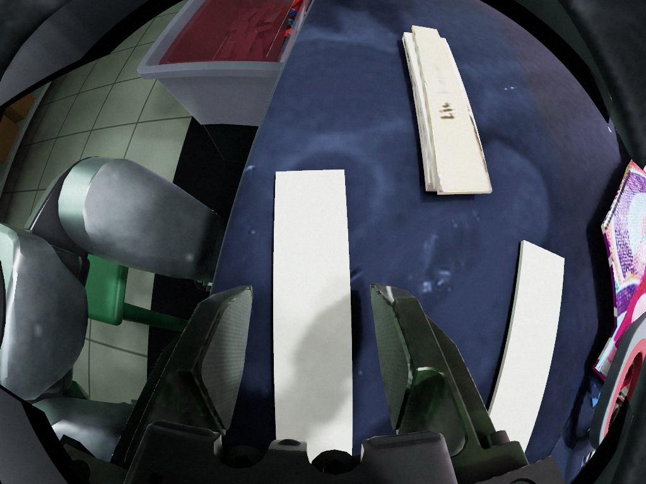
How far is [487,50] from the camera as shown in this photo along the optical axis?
16.2 cm

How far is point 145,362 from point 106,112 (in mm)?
1142

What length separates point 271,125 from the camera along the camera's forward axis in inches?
5.53

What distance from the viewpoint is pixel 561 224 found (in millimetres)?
128

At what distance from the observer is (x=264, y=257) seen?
12.4 cm

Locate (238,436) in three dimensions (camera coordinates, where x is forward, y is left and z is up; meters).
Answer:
(0.104, 0.037, -0.084)

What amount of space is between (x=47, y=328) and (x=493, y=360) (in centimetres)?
28.0

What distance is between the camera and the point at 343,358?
11.0cm

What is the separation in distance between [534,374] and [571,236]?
0.267ft

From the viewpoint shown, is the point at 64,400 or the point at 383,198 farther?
the point at 64,400

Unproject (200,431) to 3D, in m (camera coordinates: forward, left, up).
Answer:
(0.027, 0.014, -0.022)

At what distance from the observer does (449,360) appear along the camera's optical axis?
6.1 cm

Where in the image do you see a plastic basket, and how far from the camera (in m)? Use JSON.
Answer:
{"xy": [233, 87], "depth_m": 0.543}

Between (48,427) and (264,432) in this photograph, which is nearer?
(48,427)

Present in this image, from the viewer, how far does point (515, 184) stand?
133 millimetres

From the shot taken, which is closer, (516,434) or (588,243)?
(516,434)

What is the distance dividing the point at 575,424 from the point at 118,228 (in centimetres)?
35.1

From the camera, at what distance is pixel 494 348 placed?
11.3 centimetres
